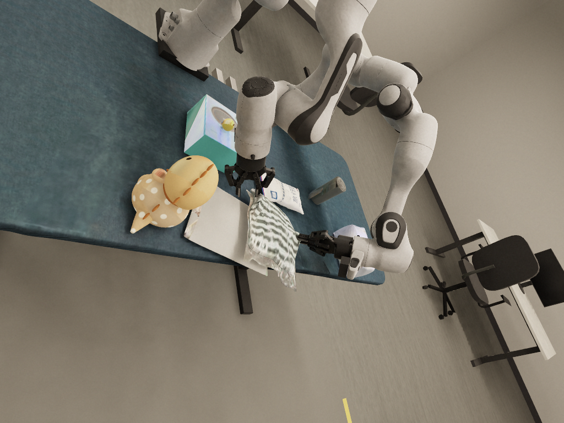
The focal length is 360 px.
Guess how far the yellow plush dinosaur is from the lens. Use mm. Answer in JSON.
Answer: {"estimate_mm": 728}
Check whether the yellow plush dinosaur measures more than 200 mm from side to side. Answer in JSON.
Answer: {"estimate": false}
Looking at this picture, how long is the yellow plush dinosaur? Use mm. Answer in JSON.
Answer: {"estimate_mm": 194}
